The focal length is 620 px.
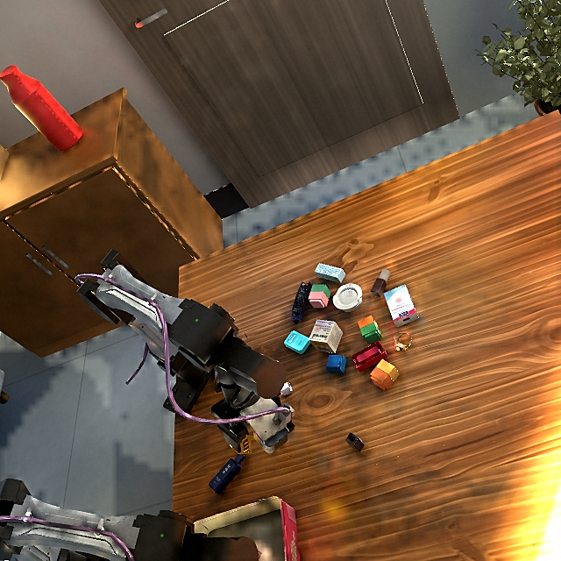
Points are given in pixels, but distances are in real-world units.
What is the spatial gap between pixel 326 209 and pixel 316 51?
1.042 meters

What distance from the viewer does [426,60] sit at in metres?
2.420

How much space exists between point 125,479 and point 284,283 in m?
1.258

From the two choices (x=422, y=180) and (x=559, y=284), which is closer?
(x=559, y=284)

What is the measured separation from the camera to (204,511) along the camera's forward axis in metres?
1.209

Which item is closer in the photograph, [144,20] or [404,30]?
[144,20]

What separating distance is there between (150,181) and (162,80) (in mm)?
391

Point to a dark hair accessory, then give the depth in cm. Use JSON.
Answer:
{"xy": [301, 308], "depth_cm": 138.0}

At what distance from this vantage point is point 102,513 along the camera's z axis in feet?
7.444

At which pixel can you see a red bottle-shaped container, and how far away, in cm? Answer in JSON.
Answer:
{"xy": [57, 134], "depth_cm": 224.2}

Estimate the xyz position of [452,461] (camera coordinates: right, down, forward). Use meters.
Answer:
(0.290, 0.305, 1.051)

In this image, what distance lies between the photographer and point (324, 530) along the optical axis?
108.0cm

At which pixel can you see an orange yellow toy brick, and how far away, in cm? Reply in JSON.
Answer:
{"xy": [386, 371], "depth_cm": 117.1}

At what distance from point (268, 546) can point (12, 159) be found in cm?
195.7

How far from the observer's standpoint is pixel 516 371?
1092 millimetres

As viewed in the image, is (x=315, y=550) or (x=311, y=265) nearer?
(x=315, y=550)

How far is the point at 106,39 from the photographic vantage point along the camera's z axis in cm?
227.1

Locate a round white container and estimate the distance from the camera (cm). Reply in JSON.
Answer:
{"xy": [342, 299], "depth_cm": 133.9}

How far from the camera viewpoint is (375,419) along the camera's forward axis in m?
1.160

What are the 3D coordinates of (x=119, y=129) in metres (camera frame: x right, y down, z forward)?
(-0.575, -0.541, 2.235)

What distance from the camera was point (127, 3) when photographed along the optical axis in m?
2.159
